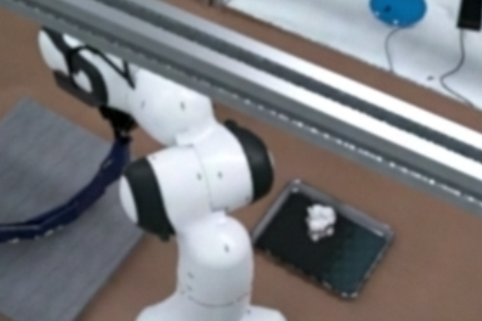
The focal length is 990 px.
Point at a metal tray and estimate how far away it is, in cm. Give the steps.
Pixel: (362, 248)
Edge pixels: (268, 207), (376, 266)
Span in the image = √((376 - 268)² + (266 - 207)²) = 123 px
Real span ≈ 26.3 cm
Depth = focal length × real span / span in the image = 990 × 26.3 / 123 = 211.7 cm
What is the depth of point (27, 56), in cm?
239.3
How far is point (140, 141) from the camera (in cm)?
226.2
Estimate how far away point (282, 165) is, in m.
2.224
